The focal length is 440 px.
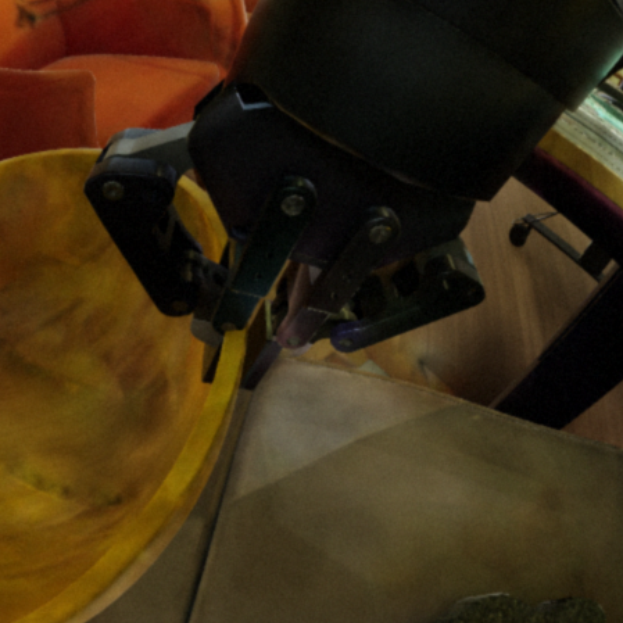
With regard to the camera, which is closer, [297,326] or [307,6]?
[307,6]

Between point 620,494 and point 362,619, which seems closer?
point 362,619

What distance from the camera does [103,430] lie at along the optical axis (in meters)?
0.25

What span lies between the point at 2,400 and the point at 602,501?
2.151 ft

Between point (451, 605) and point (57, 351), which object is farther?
point (451, 605)

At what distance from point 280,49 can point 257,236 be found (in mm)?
51

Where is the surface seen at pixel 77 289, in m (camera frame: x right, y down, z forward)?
(-0.159, -0.020, 0.274)

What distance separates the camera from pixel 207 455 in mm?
122

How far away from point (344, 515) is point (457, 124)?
39.5 centimetres

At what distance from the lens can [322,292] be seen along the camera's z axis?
134 mm

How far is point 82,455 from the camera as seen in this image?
235 mm

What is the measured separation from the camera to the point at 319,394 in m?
0.49

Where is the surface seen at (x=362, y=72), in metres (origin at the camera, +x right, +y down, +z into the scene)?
(0.009, -0.042, 0.070)

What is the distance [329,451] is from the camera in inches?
17.20

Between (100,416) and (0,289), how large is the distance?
12.3 centimetres

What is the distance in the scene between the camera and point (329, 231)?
12.4cm

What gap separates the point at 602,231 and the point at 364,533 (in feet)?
1.38

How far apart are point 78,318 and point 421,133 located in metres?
0.27

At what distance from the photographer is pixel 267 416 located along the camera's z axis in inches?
18.13

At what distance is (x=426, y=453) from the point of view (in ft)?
1.48

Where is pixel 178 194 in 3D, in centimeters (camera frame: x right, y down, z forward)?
(-6.5, -6.0, 21.1)

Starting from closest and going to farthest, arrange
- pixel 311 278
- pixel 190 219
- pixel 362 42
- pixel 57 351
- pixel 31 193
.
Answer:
pixel 362 42
pixel 311 278
pixel 190 219
pixel 31 193
pixel 57 351

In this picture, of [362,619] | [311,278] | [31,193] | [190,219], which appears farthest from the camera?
[362,619]
